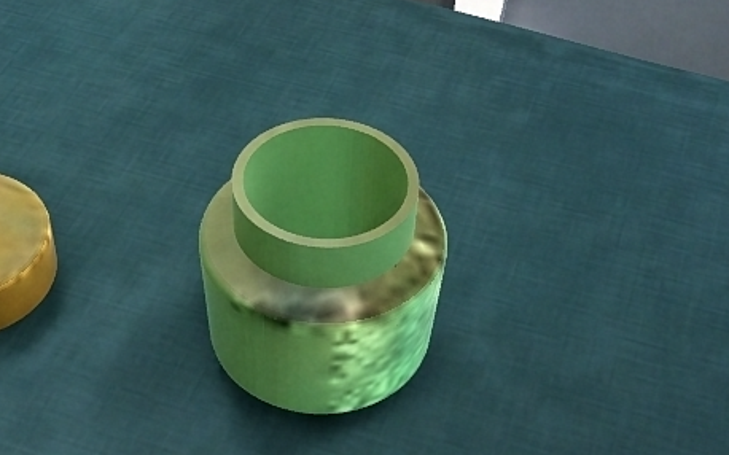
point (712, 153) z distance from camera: 38.0 cm
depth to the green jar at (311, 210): 31.7 cm
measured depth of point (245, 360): 29.5 cm
